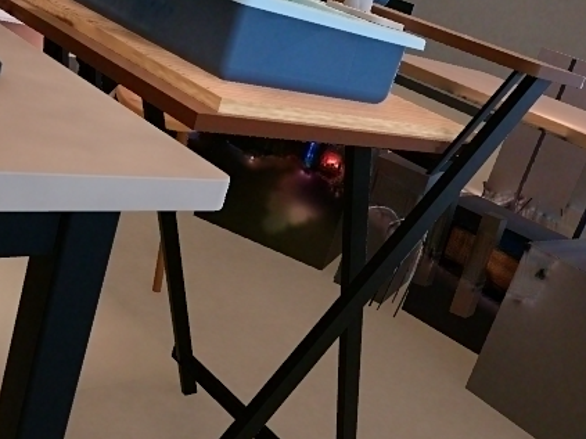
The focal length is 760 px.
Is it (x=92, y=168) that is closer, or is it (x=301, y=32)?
(x=92, y=168)

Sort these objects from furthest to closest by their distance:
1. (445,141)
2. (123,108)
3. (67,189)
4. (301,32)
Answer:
(445,141) > (301,32) > (123,108) > (67,189)

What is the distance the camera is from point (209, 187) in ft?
1.539

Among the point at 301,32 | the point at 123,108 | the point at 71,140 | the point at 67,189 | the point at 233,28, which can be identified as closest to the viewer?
the point at 67,189

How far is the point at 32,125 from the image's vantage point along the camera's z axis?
1.503 ft

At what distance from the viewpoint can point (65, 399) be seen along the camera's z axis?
0.498 meters

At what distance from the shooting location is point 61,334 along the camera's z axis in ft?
1.548

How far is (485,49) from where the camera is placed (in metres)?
0.863

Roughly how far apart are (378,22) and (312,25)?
4.44 inches

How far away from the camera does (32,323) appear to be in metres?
0.469

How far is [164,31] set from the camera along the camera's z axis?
72.4 cm

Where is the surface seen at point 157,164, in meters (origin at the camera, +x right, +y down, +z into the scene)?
(-0.082, -0.034, 0.462)

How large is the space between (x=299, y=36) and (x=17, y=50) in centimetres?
24.6

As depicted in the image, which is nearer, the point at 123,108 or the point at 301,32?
the point at 123,108

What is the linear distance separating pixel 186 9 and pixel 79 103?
20.2cm

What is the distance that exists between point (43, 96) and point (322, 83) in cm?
30.5

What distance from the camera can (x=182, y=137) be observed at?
185.1 centimetres

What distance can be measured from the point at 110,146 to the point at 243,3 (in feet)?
0.718

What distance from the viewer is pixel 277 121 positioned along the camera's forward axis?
65.6cm

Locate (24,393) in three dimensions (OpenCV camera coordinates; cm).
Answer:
(-16.8, 10.9, 47.8)

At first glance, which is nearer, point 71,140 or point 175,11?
point 71,140

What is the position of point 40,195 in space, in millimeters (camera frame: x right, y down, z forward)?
(-130, -12, 394)

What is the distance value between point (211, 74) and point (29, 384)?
1.084 ft
